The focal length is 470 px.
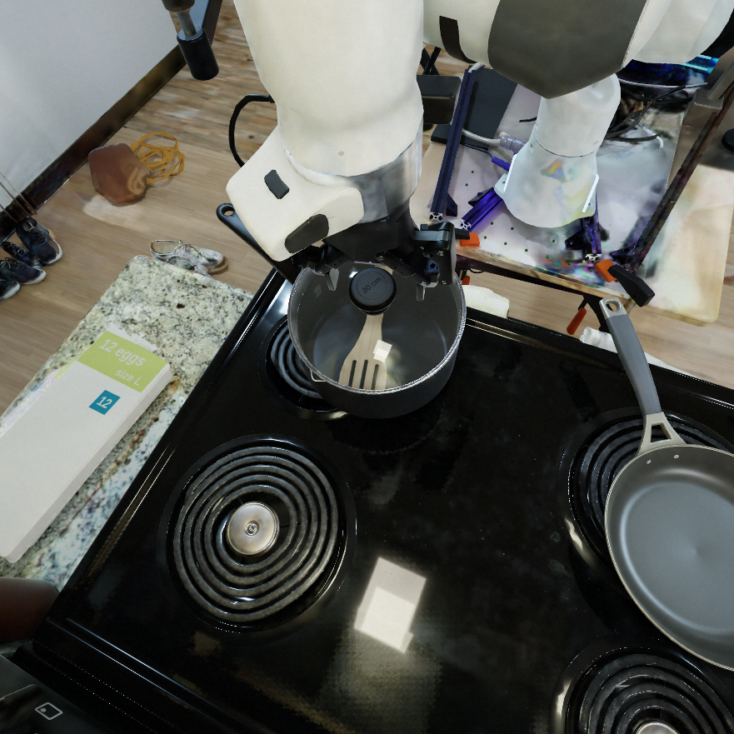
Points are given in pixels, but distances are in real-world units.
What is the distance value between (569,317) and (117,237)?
1.88 m

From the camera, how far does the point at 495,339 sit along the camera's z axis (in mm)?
654

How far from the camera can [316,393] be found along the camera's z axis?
2.013 feet

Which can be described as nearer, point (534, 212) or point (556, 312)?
point (534, 212)

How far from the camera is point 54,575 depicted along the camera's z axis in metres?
0.59

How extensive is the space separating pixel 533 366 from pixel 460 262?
0.38 m

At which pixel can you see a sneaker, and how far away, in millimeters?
[214, 261], 1854 millimeters

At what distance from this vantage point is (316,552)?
0.52 meters

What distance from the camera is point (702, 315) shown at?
0.81m

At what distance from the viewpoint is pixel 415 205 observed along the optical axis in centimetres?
96.0

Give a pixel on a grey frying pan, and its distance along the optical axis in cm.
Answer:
(690, 506), 52.4 cm

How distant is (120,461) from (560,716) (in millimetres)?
603

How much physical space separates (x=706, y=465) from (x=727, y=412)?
0.348 feet

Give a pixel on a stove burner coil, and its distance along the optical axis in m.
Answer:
[243,536], 0.536 m

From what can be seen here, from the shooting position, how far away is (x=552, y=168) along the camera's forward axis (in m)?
0.77

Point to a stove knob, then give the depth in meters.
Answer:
(8, 731), 0.288 meters

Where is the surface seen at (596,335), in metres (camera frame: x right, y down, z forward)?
(0.341, -0.048, 0.703)

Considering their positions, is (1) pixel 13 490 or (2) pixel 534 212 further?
(2) pixel 534 212

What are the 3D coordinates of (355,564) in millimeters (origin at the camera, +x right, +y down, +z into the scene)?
(-13, 222, 530)

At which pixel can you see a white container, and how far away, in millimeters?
(39, 455), 592 millimeters

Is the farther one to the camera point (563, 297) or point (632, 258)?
point (563, 297)

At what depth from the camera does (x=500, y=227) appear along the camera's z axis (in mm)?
910
